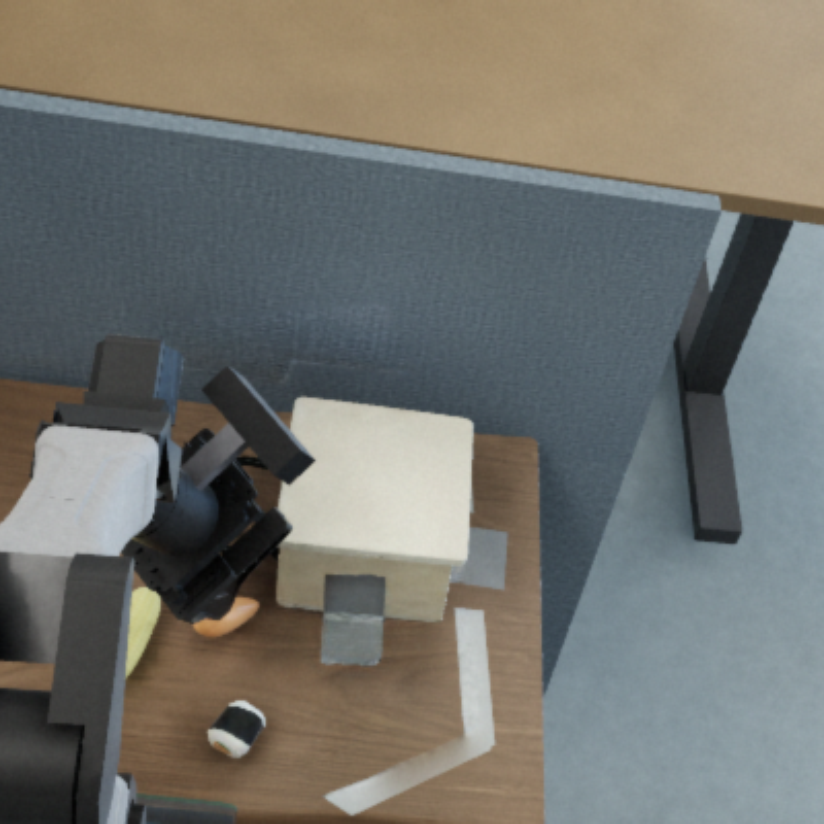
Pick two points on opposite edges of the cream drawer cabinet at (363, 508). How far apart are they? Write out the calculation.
True size ≈ 15.0 cm
Opposite edges: (278, 500), (469, 520)
Size in pixels = √((469 − 278)² + (520 − 500)²) = 192 px
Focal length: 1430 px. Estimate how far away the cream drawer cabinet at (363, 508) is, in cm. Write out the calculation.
Depth = focal length × true size ÷ size in pixels = 1430 × 15.0 ÷ 192 = 111.7 cm
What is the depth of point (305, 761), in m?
1.09
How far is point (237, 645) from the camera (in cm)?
114.1
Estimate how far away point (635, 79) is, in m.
1.77
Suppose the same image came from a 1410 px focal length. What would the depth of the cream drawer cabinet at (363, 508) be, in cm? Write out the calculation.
Depth = focal length × true size ÷ size in pixels = 1410 × 15.0 ÷ 192 = 110.2 cm
